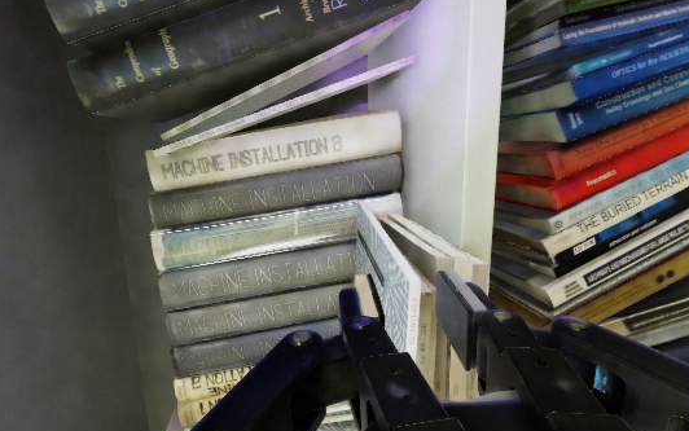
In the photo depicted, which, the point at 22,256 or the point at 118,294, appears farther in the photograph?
the point at 118,294

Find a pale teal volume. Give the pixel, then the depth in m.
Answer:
[308, 221], 0.395 m

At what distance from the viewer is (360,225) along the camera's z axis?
1.173ft

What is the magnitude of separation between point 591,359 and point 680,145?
0.485 m

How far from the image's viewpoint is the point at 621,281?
465 mm

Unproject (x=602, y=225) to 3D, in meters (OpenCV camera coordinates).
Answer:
(0.288, 0.012, 0.455)

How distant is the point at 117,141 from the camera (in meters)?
0.512

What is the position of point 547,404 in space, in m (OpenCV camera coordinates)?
(0.039, 0.037, 0.077)

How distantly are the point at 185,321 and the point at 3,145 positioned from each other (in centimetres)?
22.7

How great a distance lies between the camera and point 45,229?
370mm

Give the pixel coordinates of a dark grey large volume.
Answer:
(206, 55)

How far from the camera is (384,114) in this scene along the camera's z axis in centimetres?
39.6

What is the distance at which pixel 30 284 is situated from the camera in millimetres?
342

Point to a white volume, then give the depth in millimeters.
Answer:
[373,132], 394 millimeters

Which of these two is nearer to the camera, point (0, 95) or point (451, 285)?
point (451, 285)

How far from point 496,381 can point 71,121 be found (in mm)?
498

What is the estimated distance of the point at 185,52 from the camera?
11.60 inches

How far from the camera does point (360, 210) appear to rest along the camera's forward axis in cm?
35.4

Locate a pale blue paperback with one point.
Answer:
[617,194]

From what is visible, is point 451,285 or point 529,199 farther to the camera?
point 529,199

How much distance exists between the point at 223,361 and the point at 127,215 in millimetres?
260
